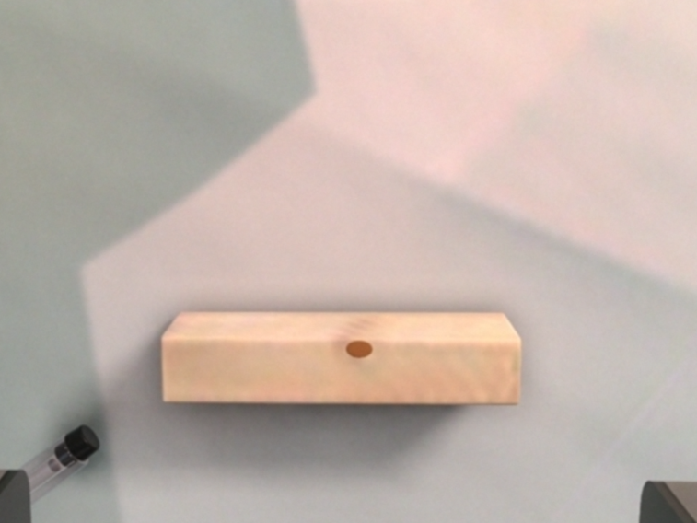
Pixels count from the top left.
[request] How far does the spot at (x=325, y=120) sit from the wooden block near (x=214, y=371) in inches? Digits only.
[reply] 2.4
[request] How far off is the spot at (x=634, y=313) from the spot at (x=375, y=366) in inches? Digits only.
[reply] 2.6
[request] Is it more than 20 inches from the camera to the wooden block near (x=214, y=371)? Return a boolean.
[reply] false
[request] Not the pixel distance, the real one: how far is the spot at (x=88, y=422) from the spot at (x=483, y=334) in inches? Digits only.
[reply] 3.8
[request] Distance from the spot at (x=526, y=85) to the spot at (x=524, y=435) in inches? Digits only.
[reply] 3.2
